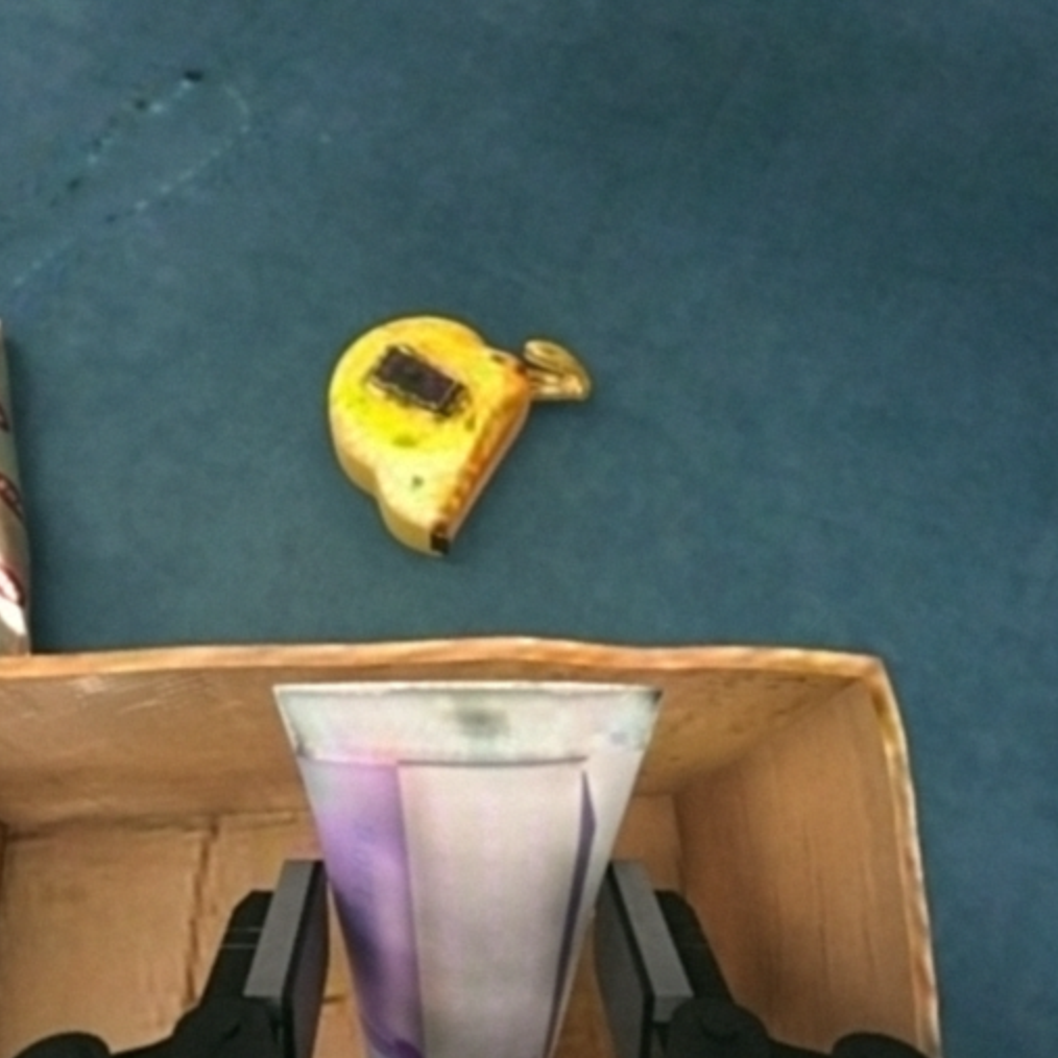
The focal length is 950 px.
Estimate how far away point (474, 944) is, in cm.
15.4
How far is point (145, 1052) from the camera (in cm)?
12.2
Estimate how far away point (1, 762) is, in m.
0.239
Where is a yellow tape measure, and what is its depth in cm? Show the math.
Position in the image: (420, 376)
Opposite edges: (361, 338), (500, 460)
Size in pixels = sqrt((500 - 361)^2 + (460 - 338)^2) = 185 px
Actual size: about 6.6 cm
Distance = focal length * actual size / size in pixels = 950 * 6.6 / 185 = 33.9 cm
